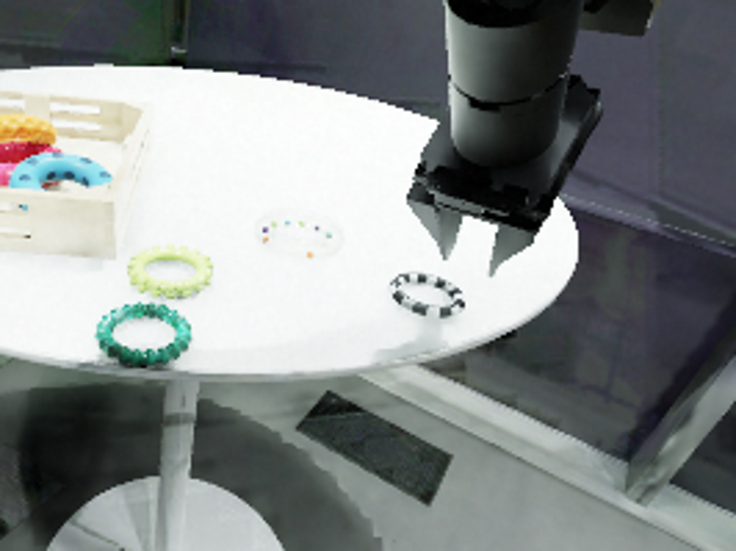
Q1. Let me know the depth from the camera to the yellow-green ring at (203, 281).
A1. approximately 16.0 inches

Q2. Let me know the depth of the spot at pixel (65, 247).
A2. approximately 15.9 inches

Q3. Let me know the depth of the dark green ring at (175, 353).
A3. approximately 13.2 inches

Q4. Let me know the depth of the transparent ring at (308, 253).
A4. approximately 18.7 inches

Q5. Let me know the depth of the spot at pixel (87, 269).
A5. approximately 15.8 inches

